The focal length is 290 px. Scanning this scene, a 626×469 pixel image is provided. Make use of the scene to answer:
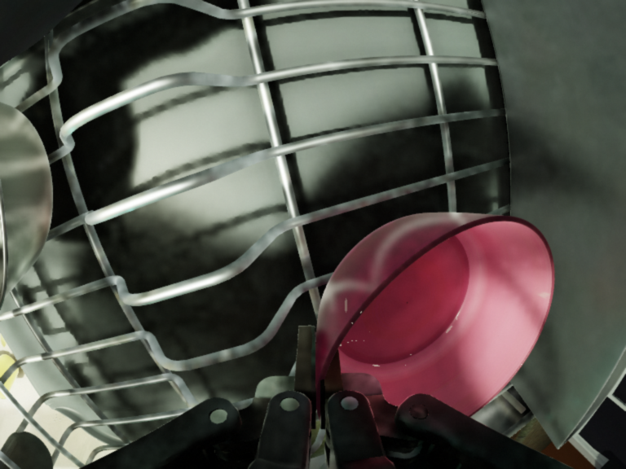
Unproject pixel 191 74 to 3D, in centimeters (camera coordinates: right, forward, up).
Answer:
(-3.5, 6.9, 4.6)

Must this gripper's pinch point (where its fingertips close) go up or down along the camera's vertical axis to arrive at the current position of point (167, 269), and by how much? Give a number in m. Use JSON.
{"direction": "up", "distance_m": 0.027}

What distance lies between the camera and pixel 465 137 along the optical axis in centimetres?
15.0

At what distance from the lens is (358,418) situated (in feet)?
0.206

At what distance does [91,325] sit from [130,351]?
0.030m

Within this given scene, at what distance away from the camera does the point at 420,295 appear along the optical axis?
14.3cm

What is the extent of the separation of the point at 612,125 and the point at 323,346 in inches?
5.55

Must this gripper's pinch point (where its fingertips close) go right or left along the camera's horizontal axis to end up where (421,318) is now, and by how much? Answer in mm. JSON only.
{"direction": "right", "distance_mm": 60}

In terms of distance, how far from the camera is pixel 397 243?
88mm

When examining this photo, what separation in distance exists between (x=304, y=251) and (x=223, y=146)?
0.061 meters

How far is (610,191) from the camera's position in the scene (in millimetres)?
71

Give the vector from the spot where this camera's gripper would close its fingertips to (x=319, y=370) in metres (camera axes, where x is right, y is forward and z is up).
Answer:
(0.000, -0.031, 0.003)

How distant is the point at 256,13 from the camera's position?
0.088 metres

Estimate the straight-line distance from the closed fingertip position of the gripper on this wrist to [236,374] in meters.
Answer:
0.085

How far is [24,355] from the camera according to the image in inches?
4.87

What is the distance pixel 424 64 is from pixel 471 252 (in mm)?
107

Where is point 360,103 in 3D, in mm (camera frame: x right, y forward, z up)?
(24, 130, 65)

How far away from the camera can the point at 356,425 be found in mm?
60

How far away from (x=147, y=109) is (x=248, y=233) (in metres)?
0.079

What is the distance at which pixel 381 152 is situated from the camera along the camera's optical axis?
5.53 inches

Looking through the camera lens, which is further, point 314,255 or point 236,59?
point 314,255

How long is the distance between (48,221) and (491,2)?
237mm

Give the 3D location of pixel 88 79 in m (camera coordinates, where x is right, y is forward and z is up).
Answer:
(-0.110, 0.095, 0.076)

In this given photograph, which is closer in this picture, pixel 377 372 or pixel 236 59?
pixel 236 59

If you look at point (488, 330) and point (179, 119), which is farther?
point (488, 330)
